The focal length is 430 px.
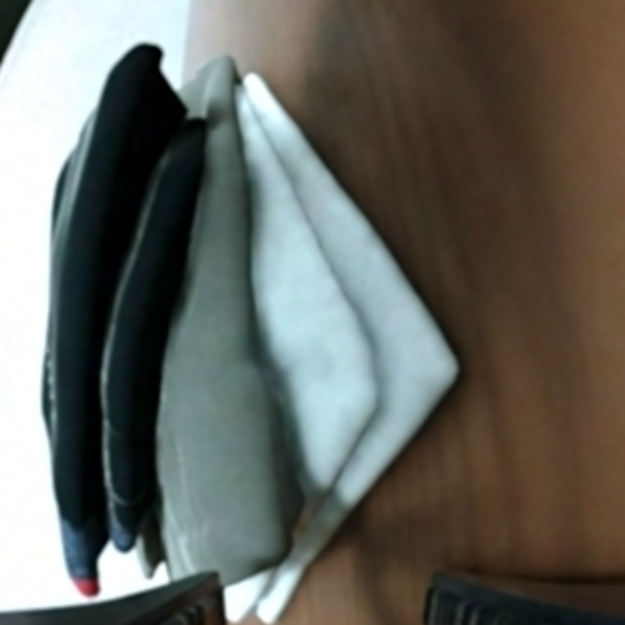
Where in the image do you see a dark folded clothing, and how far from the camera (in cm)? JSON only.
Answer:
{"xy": [119, 221], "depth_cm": 13.4}

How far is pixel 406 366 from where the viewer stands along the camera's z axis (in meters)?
0.076

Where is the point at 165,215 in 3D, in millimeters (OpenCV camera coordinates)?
(-44, -29, 121)

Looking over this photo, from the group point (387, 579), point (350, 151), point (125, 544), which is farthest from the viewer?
point (125, 544)

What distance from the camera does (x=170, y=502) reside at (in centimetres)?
12.8

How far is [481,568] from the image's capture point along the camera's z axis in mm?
63

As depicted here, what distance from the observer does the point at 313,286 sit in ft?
0.308

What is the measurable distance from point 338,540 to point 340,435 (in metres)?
0.052

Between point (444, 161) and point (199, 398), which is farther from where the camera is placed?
point (199, 398)

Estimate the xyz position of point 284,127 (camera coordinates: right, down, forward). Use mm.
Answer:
(-9, -65, 141)

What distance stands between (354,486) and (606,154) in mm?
83

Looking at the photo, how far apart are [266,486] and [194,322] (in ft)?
0.157

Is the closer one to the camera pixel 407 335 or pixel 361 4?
pixel 407 335

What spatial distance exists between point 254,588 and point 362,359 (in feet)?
0.386

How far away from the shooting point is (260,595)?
0.145 metres

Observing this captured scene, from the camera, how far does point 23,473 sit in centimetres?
44.0

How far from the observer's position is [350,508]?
3.94 inches

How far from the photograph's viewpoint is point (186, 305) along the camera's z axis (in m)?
0.130
